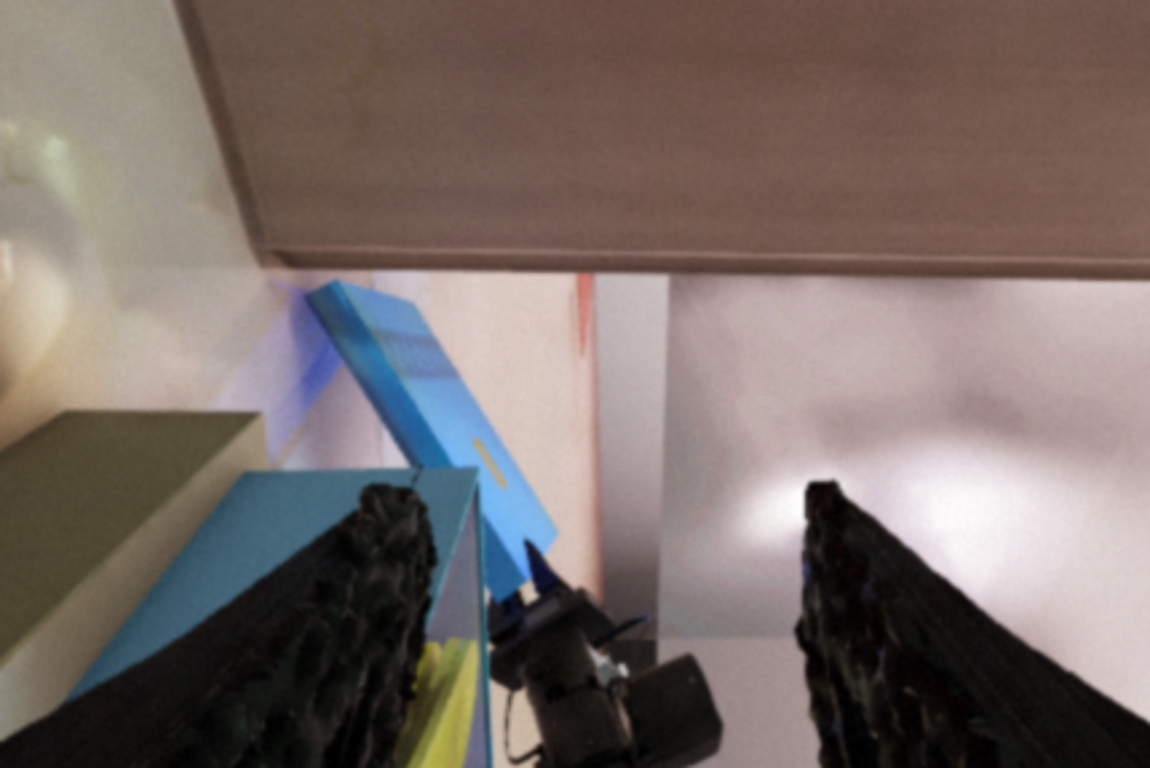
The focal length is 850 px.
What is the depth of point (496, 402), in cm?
163.0
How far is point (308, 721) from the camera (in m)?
0.065
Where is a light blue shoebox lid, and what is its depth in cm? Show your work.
Pixel: (453, 429)
Edges: (347, 281), (531, 573)
Apparent size = √((531 − 347)² + (573 − 281)²) = 345 px
Real size ≈ 29.4 cm
Distance = focal length × real size ÷ apparent size = 850 × 29.4 ÷ 345 = 72.4 cm
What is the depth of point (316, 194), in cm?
59.5
